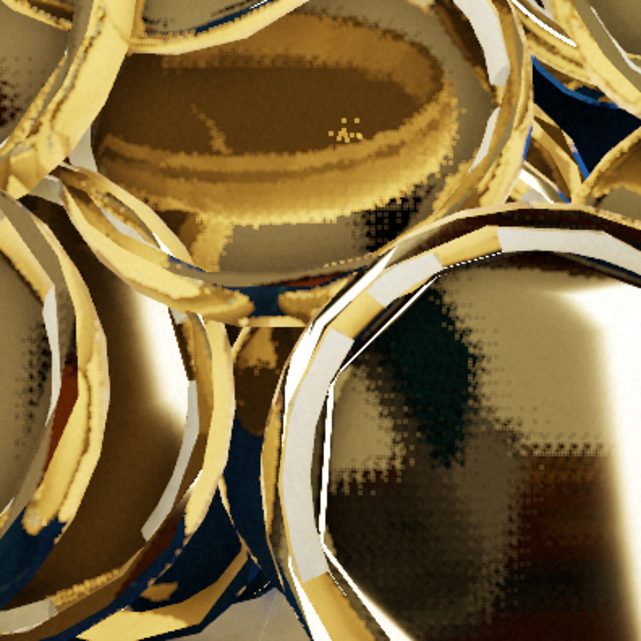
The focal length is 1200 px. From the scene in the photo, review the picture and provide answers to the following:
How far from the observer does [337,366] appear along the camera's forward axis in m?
0.150

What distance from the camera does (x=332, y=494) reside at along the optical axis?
0.503 ft

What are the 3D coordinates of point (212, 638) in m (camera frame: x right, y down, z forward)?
(-0.022, 0.065, 0.248)

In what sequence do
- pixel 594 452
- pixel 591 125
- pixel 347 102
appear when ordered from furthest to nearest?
pixel 591 125
pixel 347 102
pixel 594 452

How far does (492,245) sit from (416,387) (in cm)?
2.0

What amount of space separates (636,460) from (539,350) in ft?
0.058

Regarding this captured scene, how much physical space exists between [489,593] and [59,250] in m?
0.066

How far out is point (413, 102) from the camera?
0.540ft

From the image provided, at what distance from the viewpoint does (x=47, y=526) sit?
0.126 meters

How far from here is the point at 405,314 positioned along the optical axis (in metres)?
0.152

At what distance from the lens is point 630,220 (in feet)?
0.453

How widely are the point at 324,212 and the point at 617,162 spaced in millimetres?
51

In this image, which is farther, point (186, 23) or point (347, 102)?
point (347, 102)

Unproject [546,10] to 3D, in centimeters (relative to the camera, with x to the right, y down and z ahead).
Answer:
(3.3, -4.5, 17.1)

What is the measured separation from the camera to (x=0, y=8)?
0.153 m

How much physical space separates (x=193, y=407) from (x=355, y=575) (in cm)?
3.0

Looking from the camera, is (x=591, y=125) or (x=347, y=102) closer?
(x=347, y=102)

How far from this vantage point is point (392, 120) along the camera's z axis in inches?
6.45

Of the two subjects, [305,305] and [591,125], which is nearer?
[305,305]

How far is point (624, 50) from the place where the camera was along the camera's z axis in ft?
0.570

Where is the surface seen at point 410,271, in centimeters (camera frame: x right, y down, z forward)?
(1.1, -0.6, 14.6)

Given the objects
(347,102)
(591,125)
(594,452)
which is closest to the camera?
(594,452)
